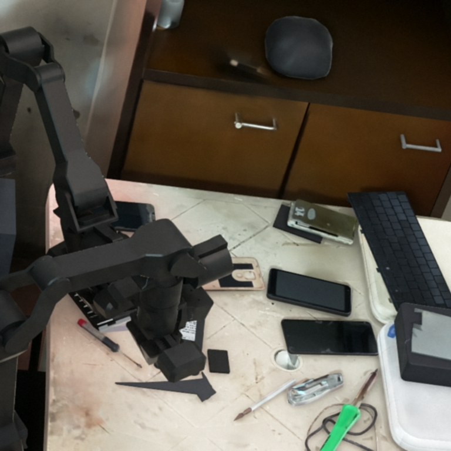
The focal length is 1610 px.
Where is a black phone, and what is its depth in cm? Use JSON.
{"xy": [347, 341], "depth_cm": 274.4}
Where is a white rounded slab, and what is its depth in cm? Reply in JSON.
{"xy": [446, 242], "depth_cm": 294.5}
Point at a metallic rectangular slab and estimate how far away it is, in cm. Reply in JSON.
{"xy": [306, 228], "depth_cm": 292.1}
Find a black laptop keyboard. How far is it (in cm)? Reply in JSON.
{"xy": [410, 280], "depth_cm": 283.8}
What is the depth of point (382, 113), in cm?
297.8
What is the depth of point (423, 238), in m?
2.930
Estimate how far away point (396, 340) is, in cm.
272.5
